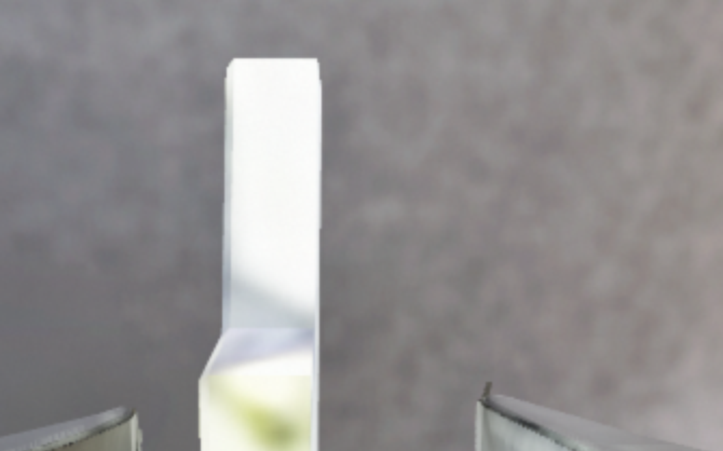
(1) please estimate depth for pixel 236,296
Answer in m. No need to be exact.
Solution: The depth is 0.08m.
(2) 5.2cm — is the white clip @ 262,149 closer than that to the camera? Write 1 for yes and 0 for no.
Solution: 0
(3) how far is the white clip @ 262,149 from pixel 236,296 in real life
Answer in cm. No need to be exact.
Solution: I get 2cm.
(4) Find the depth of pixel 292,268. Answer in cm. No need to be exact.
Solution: I'd say 8cm.
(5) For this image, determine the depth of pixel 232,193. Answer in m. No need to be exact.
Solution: The camera is 0.08m from pixel 232,193.
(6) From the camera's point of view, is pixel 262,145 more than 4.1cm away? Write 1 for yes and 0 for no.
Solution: 1
